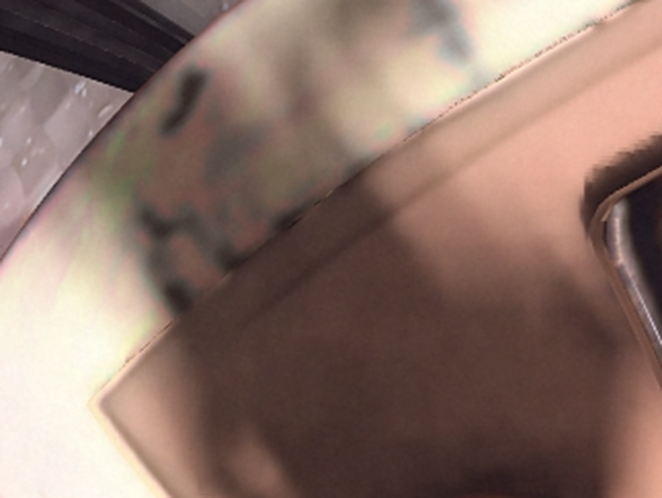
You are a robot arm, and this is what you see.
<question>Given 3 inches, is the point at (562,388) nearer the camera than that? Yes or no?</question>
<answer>No.</answer>
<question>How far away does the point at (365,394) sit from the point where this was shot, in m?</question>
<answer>0.130 meters from the camera.</answer>
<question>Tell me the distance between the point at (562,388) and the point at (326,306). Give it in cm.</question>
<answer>They're about 6.6 centimeters apart.</answer>
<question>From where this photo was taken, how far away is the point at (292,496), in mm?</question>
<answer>138 millimeters from the camera.</answer>
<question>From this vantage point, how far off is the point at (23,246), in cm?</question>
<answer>The point at (23,246) sits about 16.1 centimeters away.</answer>
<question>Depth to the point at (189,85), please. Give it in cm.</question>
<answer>Looks like 14.0 centimeters.</answer>
